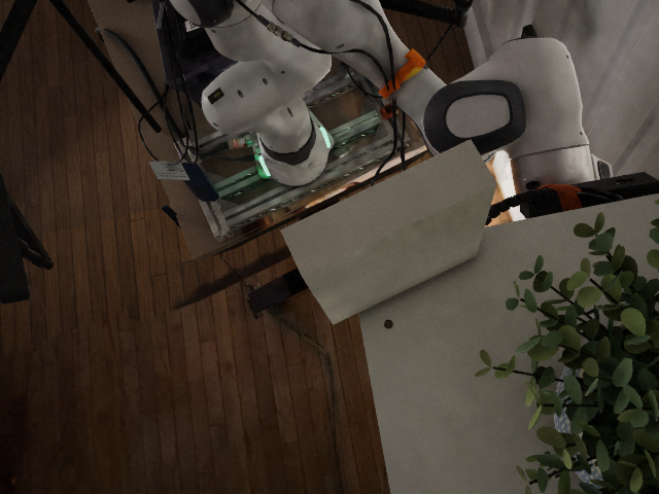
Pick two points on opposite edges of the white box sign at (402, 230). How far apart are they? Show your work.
Actual size ≈ 14.6 cm
Edges: (303, 279), (496, 186)
Size in pixels = √((496 − 303)² + (279 − 186)²) = 214 px
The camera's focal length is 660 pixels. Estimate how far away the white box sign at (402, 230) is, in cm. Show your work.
Distance from the camera = focal length × actual size ÷ size in pixels = 660 × 14.6 ÷ 214 = 45.0 cm
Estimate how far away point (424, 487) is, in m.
0.56
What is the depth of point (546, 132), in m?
0.73
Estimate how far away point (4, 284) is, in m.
0.78
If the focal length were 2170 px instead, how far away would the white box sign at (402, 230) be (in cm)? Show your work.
Distance from the camera = focal length × actual size ÷ size in pixels = 2170 × 14.6 ÷ 214 = 148.0 cm
